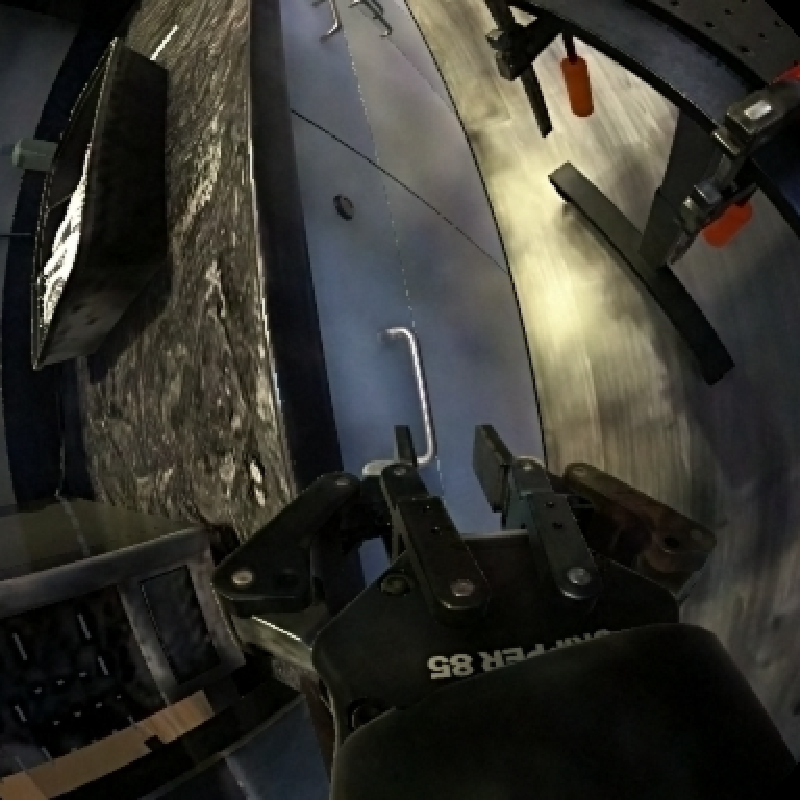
Question: Say the move that gets the fingers lined up with the black tray at (109, 255). Reply in plain English.
Answer: 8.2 inches to the left and 3.8 inches up, then it's aligned.

Question: lateral offset of the surface at (159, 121) from the end effector's fingertips. Tell me briefly.
Answer: 9.0 inches to the left, roughly.

Question: Determine the displacement, expressed in the gripper frame, that brings the fingertips to the surface at (209, 451). Reply in plain English.
Answer: Should be 5.3 inches to the left, 1.3 inches down and 2.1 inches forward.

Question: How far does the surface at (215, 467) sit from the gripper fingertips? Tell me briefly.
Answer: About 5.6 inches straight-line.

Question: In gripper-forward terms, how far away is the black tray at (109, 255) from the tips? Tell me briefly.
Answer: 3.0 inches forward.

Question: How far must I push the gripper forward so the fingertips line up with the surface at (159, 121)? Tell me briefly.
Answer: Close to 6.9 inches.

Question: up or down in the cam view to aim at the surface at (159, 121)
Tell me briefly.
Answer: Looks like up.

